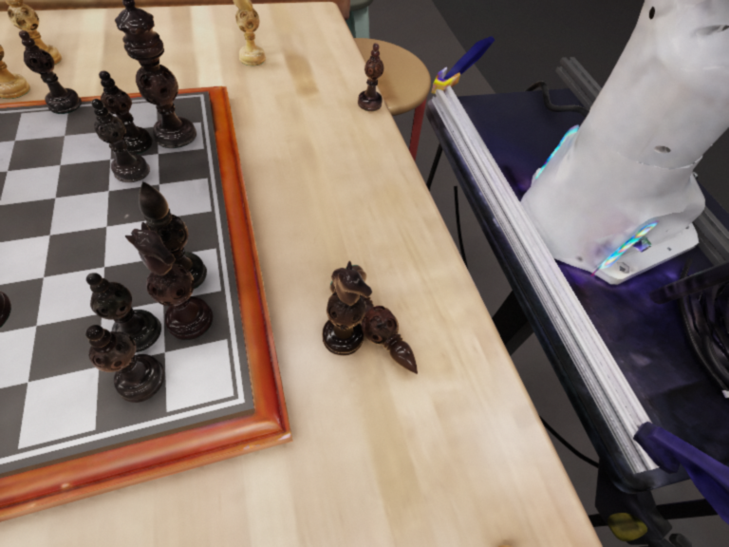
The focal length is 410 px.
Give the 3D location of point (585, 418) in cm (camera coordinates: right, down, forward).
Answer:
(21.3, 14.0, 39.8)

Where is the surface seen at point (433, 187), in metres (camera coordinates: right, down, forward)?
(0.305, -0.381, 1.832)

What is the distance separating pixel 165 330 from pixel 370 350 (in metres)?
0.143

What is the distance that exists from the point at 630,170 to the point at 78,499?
0.492 meters

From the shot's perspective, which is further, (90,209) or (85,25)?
(85,25)

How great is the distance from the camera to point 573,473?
3.980 feet

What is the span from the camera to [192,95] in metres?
0.425

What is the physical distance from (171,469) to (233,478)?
0.120 feet

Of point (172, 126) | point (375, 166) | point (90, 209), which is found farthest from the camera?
point (375, 166)

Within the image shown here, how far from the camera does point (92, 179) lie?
0.350 metres

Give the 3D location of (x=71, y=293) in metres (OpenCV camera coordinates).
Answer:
(-0.205, 0.014, 0.289)

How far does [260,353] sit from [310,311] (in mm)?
57

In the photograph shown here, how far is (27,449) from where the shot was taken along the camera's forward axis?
9.18 inches

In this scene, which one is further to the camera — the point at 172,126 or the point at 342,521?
the point at 172,126

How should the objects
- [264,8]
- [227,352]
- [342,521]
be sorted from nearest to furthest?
1. [342,521]
2. [227,352]
3. [264,8]

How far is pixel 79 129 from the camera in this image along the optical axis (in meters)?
0.382

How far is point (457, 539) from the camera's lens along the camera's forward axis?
0.803ft

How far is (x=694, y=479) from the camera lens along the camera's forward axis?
0.328 metres

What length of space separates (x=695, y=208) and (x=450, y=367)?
36.6 cm

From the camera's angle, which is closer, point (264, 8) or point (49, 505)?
point (49, 505)

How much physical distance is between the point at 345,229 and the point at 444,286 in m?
0.101

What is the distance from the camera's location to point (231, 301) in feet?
0.974

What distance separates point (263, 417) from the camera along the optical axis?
25.5 centimetres
